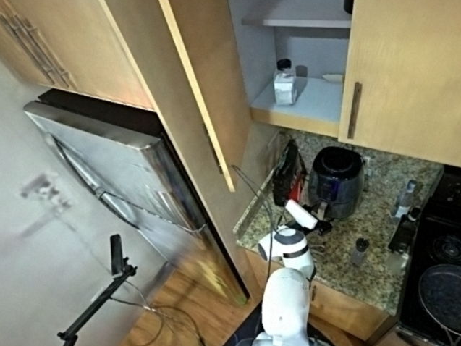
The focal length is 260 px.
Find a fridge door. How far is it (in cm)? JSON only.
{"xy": [195, 254], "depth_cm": 143.2}
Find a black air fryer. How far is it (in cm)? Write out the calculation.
Location: (337, 171)
Edges: (309, 180), (362, 189)
Apparent size = sqrt((362 - 309)**2 + (189 - 180)**2) = 54 px
Real size ~ 27.2 cm
Depth = focal length * real size / apparent size = 260 * 27.2 / 54 = 131.0 cm
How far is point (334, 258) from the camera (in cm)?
129.4
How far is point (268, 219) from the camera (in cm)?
150.0
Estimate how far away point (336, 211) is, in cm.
133.4
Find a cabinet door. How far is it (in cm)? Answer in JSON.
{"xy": [199, 6], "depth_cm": 60.1}
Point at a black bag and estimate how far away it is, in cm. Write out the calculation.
Location: (281, 187)
Edges: (274, 203), (296, 147)
Apparent size = sqrt((296 - 274)**2 + (203 - 147)**2) = 60 px
Real size ~ 35.5 cm
Depth = focal length * real size / apparent size = 260 * 35.5 / 60 = 153.8 cm
